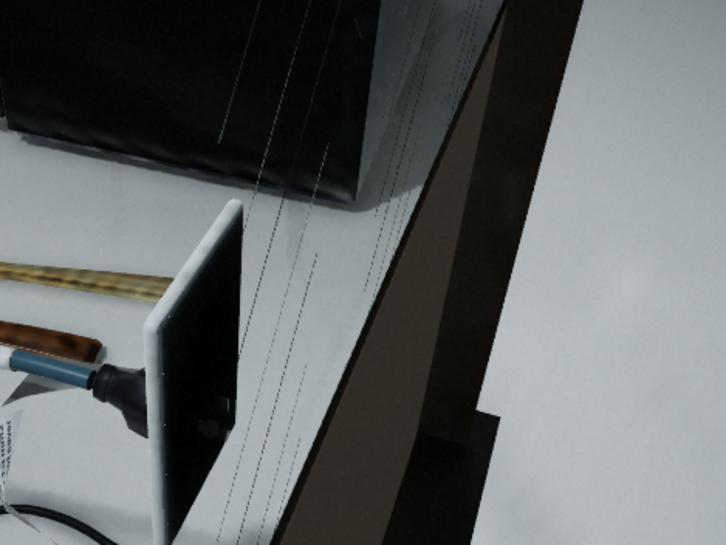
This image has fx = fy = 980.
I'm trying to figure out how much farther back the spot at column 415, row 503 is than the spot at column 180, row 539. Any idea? 1.189m
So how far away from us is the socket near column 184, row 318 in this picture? 0.325m
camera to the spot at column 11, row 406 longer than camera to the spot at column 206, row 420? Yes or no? yes
